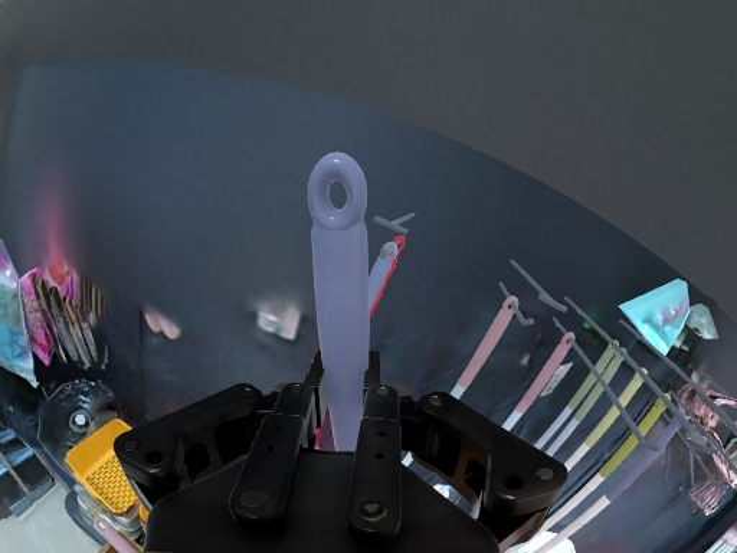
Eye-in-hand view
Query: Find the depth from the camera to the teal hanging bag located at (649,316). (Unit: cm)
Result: The teal hanging bag located at (649,316) sits about 35.3 centimetres away.
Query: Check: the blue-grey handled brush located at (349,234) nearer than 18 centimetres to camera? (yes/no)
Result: Yes.
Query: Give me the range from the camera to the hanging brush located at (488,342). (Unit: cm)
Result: The camera is 42.7 centimetres from the hanging brush located at (488,342).
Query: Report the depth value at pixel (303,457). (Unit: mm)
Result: Around 79 millimetres.
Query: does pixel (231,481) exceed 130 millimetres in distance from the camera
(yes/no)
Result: No.
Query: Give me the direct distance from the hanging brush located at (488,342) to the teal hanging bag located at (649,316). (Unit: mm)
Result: 264 millimetres or so.
